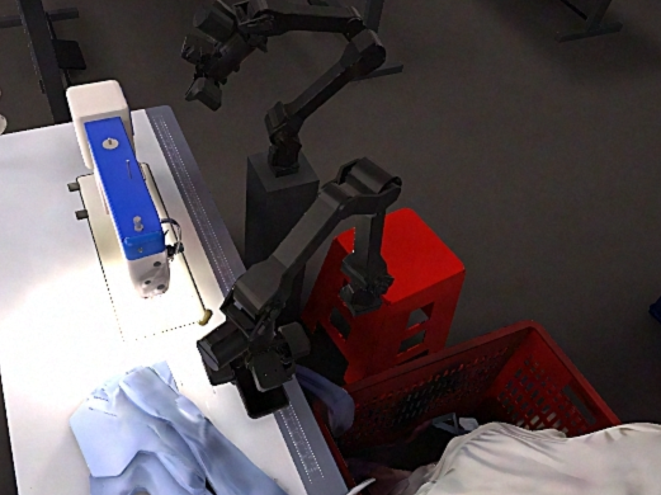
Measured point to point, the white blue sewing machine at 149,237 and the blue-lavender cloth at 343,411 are 0.60 m apart.
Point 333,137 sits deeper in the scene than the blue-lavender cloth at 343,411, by 1.48 m.
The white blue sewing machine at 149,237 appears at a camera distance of 1.00 m.
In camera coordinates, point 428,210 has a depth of 2.57 m.
